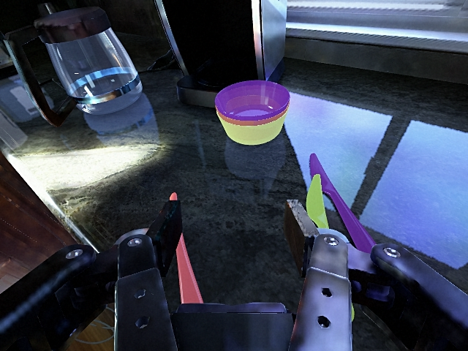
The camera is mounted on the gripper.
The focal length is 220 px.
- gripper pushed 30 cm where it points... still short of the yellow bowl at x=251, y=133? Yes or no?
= no
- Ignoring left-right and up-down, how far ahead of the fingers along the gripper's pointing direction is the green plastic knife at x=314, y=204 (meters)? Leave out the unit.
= 0.127
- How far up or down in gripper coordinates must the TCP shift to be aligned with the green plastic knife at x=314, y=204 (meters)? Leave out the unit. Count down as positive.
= 0.061
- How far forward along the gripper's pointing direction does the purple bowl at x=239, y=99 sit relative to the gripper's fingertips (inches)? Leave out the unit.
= 12.4
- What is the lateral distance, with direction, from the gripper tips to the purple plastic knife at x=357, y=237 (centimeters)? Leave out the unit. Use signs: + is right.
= 13.3
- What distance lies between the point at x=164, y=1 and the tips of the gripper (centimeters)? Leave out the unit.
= 44.4
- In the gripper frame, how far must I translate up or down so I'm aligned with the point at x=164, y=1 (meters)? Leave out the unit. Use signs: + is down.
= -0.223
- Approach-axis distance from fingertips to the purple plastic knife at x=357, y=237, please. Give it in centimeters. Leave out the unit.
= 8.3
